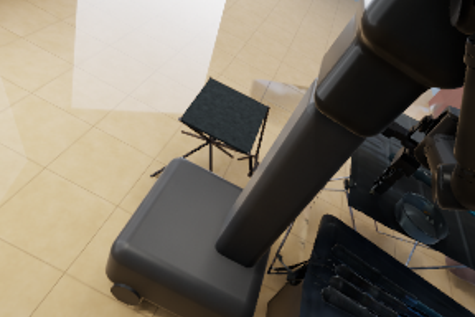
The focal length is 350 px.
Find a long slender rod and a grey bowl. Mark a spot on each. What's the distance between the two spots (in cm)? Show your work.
Long slender rod: pixel (347, 291), depth ≈ 85.2 cm
Grey bowl: pixel (409, 213), depth ≈ 105.1 cm
Offset in the image plane ≈ 30.1 cm
Depth offset = 105.1 - 85.2 = 19.9 cm
Straight-line distance = √(offset in the image plane² + depth offset²) = √(30.1² + 19.9²) = 36.1 cm
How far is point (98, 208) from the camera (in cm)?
129.5
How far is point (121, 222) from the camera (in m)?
1.29
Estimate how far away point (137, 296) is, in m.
1.05
